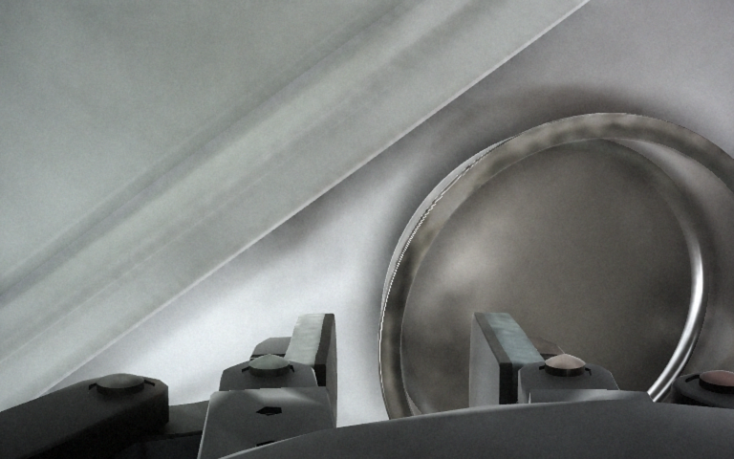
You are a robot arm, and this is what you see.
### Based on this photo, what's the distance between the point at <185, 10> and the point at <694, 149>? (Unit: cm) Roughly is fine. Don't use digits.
eleven centimetres

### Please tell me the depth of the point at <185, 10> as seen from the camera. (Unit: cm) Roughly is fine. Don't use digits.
eighteen centimetres

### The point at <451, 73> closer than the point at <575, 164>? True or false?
true

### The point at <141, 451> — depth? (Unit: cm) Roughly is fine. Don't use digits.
ten centimetres

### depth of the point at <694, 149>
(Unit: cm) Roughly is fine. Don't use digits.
nineteen centimetres

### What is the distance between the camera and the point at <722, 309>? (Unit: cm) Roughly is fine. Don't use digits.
twenty-two centimetres

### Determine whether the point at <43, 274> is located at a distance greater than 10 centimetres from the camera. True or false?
true

